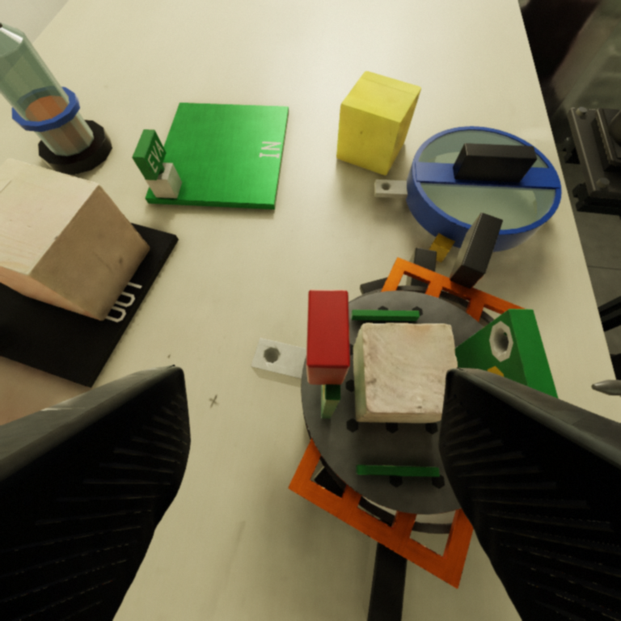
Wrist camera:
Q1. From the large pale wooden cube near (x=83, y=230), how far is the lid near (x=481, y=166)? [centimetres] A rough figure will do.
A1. 32 cm.

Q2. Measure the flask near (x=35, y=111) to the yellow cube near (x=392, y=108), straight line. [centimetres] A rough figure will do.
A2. 33 cm.

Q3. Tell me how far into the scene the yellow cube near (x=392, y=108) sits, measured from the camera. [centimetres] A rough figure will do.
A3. 29 cm.

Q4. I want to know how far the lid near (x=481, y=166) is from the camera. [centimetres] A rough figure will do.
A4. 27 cm.

